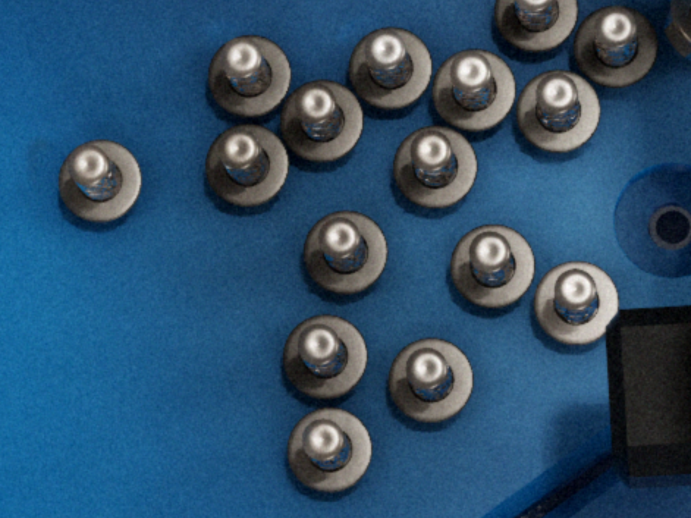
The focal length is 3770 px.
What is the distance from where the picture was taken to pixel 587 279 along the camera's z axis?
1425 mm

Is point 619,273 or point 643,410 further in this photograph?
point 619,273

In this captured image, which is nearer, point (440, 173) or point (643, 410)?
point (643, 410)

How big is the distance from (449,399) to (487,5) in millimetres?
160

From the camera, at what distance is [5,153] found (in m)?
1.499

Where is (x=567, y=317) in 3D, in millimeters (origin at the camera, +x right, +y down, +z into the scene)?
(85, 23, 1449)

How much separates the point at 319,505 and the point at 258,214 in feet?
0.386

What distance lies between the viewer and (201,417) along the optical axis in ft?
4.841

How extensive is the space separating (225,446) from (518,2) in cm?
20.8

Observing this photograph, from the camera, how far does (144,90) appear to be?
1.499 m

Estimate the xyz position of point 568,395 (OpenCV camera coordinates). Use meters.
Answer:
(0.087, 0.053, 1.466)

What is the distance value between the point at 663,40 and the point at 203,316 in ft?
0.694

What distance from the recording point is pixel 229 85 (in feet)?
4.862

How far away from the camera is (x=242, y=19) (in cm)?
150.0

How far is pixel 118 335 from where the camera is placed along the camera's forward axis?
148.3cm

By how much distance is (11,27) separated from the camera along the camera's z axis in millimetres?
1507
